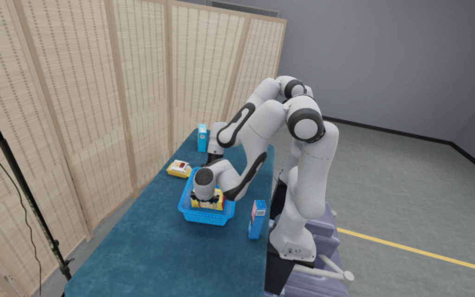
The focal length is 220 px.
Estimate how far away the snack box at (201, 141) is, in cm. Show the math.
Physical span ≈ 21.1 cm
Edges: (201, 152), (202, 123)
Span in pixels = √((202 − 201)² + (152 − 123)²) = 29 px
Depth = focal length × physical span ÷ span in pixels = 220 × 21.1 ÷ 29 = 160.1 cm
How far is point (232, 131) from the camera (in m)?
1.072
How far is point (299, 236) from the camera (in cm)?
97.2
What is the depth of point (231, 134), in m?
1.071
